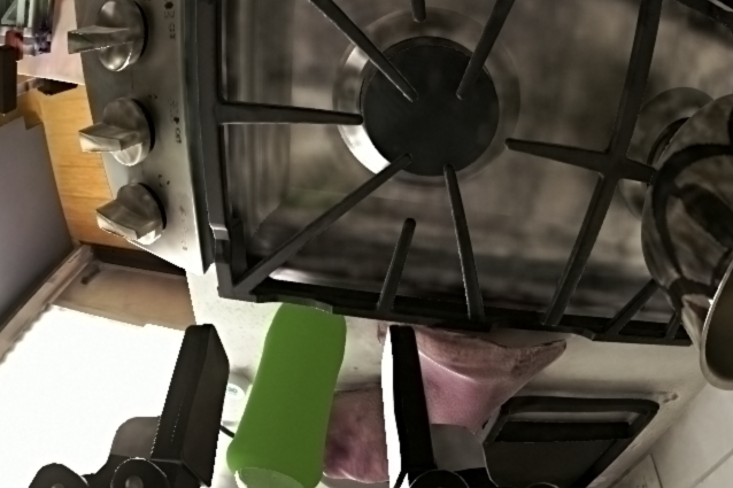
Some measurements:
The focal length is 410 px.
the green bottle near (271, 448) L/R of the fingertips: Left
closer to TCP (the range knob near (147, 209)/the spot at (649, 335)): The range knob near (147, 209)
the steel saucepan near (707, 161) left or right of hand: Right
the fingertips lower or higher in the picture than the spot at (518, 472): Higher
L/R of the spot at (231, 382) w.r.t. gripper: Left
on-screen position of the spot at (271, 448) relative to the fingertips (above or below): Below
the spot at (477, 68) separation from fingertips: 0.17 meters
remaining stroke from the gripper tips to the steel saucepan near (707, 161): 0.08 meters
